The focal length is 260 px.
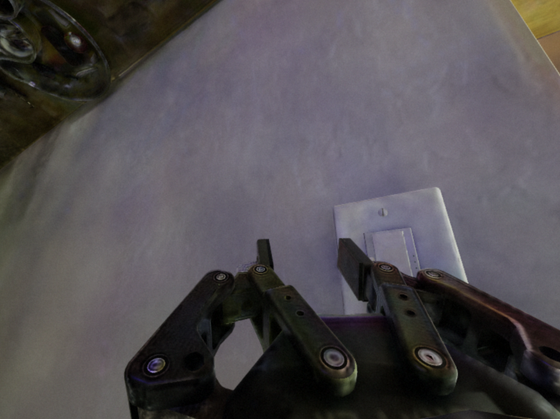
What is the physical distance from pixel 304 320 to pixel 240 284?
4.4cm

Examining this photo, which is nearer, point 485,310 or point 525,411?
point 525,411

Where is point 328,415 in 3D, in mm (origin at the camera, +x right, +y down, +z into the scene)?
(11, 48, 64)

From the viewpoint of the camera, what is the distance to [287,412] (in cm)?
6.3

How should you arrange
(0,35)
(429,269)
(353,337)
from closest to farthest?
1. (353,337)
2. (429,269)
3. (0,35)

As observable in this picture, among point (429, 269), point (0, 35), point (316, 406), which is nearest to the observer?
point (316, 406)

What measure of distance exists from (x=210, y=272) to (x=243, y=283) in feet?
0.05

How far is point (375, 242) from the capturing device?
0.21m

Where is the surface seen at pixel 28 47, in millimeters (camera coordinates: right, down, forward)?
(-594, -380, 528)

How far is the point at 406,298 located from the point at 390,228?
0.12 m

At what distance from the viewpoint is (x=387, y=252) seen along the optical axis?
0.661 ft

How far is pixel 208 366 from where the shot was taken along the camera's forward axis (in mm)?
71

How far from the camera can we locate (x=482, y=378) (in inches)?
3.06

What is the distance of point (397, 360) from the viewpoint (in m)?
0.08

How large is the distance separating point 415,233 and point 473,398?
140mm

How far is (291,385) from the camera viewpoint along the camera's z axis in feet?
0.23

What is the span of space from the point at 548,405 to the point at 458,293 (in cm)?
4.3

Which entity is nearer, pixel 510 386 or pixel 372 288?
pixel 510 386

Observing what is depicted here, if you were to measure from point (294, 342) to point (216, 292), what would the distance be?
4.0 centimetres

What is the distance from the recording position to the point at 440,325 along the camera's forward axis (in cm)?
12.8

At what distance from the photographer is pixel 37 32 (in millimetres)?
506

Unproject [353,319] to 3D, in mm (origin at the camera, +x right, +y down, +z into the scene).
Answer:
(25, 39, 97)

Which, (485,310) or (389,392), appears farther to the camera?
(485,310)
